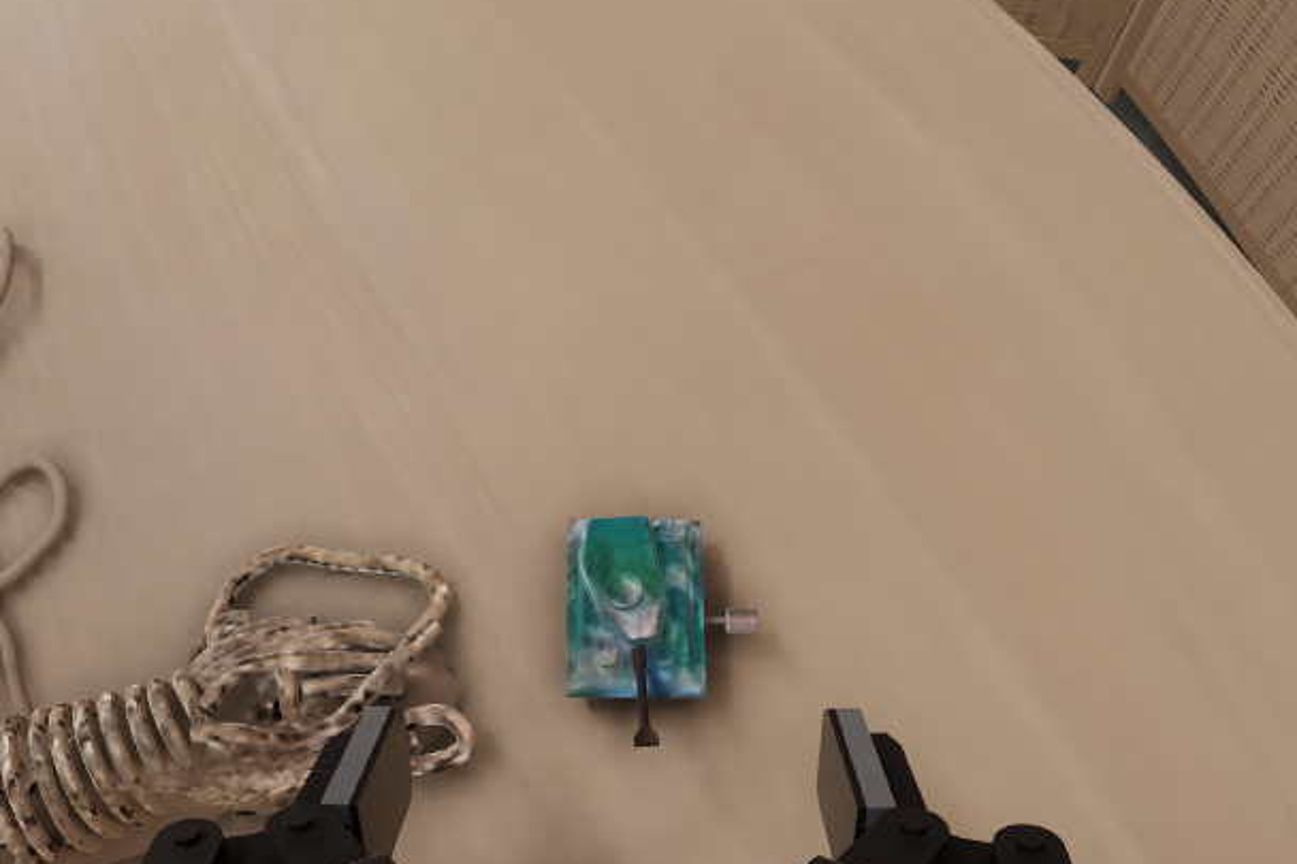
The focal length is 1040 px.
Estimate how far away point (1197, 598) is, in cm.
27.9
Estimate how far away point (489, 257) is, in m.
0.316
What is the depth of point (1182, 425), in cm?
29.8
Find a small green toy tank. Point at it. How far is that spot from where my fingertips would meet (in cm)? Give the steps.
Where the fingertips would meet: pixel (613, 737), depth ≈ 20.8 cm
Small green toy tank: pixel (655, 587), depth ≈ 25.1 cm
Forward = object depth − fingertip depth = 25.1 − 20.8 = 4.3 cm
Right of the fingertips ≈ 0.9 cm
Down from the fingertips ≈ -2.9 cm
Straight-line distance = √(forward² + right² + down²) = √(4.3² + 0.9² + (-2.9)²) = 5.3 cm
